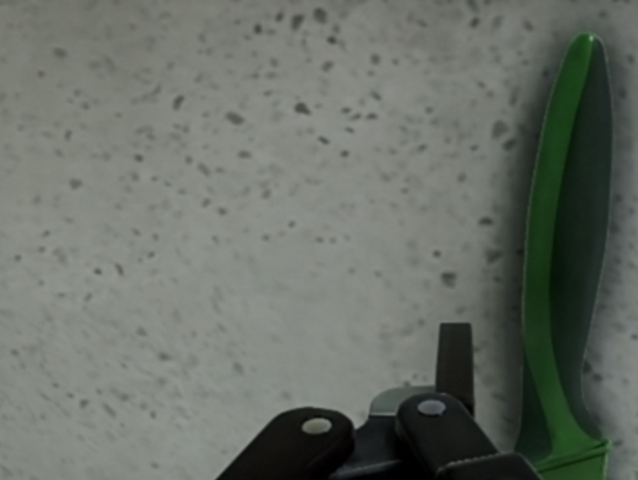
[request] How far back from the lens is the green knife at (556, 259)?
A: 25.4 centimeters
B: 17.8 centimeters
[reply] B
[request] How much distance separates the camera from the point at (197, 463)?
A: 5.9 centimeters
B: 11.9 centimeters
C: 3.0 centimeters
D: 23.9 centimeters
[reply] D
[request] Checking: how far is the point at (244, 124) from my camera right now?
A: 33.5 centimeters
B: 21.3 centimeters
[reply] B
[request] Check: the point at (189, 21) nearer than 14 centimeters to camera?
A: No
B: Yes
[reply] A
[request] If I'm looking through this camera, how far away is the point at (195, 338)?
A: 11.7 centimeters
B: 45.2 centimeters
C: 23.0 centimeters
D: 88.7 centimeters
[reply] C
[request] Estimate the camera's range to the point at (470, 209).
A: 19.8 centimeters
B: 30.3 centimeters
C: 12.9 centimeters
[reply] A
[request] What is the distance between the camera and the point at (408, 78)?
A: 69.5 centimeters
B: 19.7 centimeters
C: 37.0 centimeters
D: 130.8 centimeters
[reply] B
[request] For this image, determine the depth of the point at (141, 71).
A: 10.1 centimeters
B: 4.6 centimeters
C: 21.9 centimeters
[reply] C
